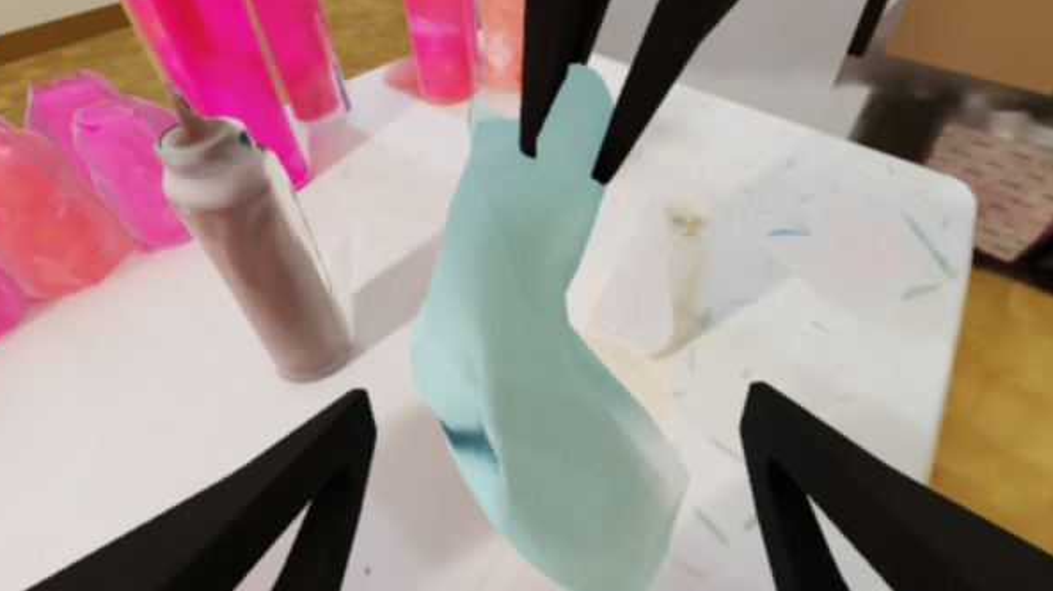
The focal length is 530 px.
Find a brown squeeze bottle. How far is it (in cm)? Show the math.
Position in the image: (253, 231)
Edge pixels: (222, 278), (307, 223)
Apparent size = √((307 − 222)² + (278 − 223)²) = 101 px
Real size ≈ 6.2 cm
Distance from the camera = focal length × real size ÷ apparent size = 530 × 6.2 ÷ 101 = 32.5 cm
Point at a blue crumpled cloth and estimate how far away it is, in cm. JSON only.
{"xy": [524, 228], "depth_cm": 9.1}
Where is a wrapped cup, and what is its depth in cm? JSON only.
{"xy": [4, 180], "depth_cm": 39.9}
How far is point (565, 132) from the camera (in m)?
0.093
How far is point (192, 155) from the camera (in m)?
0.274
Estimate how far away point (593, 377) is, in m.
0.074
